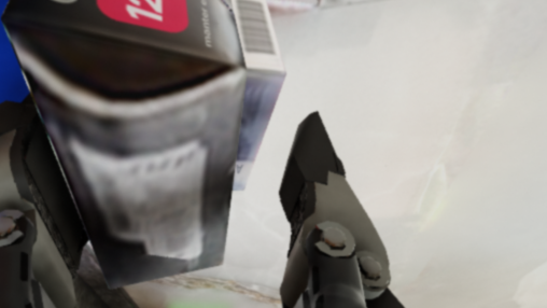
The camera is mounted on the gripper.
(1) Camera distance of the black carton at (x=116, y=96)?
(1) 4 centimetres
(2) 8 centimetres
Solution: (2)
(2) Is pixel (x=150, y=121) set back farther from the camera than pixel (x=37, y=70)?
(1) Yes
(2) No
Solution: (1)
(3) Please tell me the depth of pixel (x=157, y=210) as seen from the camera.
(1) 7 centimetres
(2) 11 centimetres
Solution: (2)
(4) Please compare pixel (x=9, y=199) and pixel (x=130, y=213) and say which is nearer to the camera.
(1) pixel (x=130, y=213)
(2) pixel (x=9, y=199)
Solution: (2)
